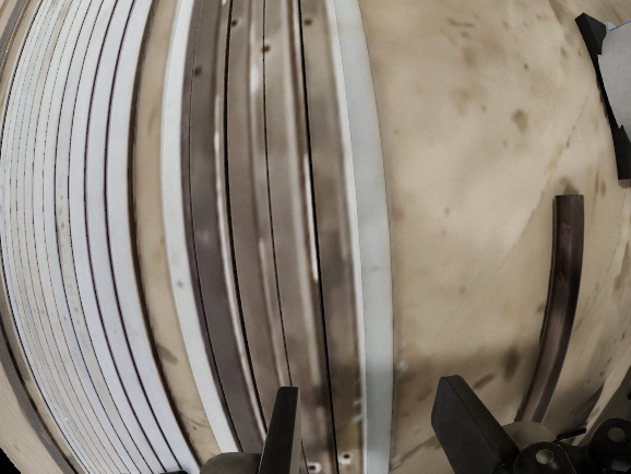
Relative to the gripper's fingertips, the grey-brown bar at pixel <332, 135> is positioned 10 millimetres left, 99 millimetres up and 75 millimetres forward.
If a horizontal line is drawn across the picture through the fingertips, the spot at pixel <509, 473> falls below it.
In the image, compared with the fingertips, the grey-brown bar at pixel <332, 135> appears higher.
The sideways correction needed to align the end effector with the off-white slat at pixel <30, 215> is 282 millimetres left.
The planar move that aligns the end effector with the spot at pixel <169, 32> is 129 millimetres left and 192 millimetres up.
